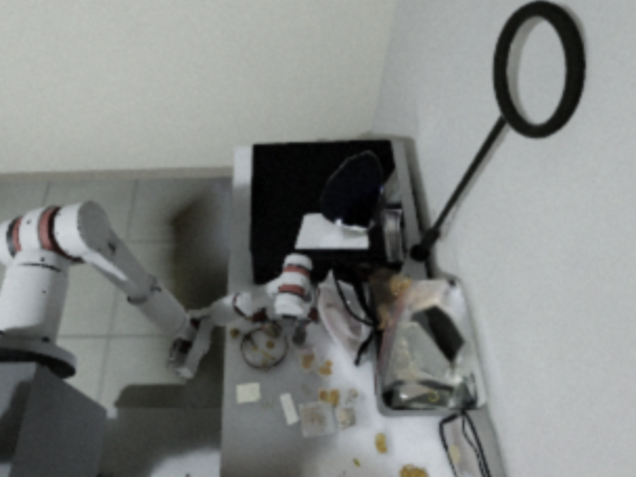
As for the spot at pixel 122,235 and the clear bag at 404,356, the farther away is the spot at pixel 122,235.
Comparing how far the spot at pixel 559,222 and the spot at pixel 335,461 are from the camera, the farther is the spot at pixel 335,461.
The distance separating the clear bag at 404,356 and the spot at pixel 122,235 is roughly 64in.
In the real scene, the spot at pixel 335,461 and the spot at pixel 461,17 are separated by 39in, point to point.
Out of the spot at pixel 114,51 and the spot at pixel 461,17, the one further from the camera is the spot at pixel 114,51.
